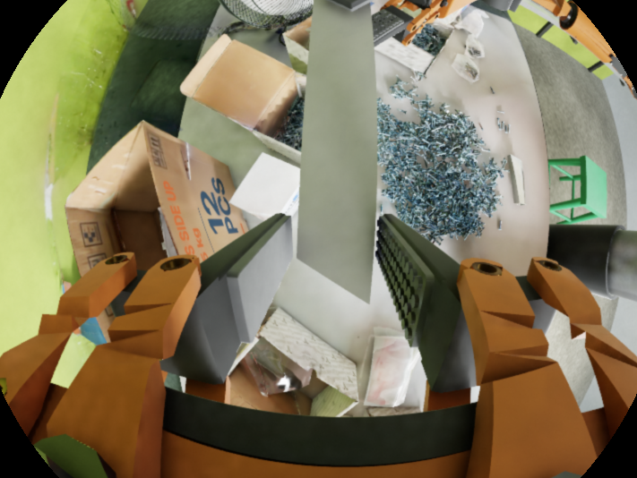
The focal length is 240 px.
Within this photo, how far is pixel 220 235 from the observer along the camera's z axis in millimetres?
321

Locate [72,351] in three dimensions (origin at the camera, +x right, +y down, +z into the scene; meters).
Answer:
(-0.778, 0.348, 0.413)

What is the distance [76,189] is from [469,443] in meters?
0.42

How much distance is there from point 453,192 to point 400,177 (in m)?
0.11

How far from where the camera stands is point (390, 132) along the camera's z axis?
39.8 cm

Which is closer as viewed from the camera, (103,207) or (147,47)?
(103,207)

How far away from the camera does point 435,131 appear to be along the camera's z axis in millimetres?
391

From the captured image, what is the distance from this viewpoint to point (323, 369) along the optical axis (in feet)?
1.13

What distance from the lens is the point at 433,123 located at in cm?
39.2

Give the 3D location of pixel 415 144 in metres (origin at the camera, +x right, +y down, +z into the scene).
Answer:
(0.176, -0.173, 0.395)

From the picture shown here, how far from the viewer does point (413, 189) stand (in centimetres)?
40.1

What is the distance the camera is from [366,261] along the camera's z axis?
9.4 centimetres

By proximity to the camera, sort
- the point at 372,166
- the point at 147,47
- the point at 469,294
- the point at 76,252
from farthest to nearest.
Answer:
1. the point at 147,47
2. the point at 76,252
3. the point at 372,166
4. the point at 469,294

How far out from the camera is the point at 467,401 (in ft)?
0.12

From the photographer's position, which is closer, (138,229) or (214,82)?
(214,82)

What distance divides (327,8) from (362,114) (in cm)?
7.0

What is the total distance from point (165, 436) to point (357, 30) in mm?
143
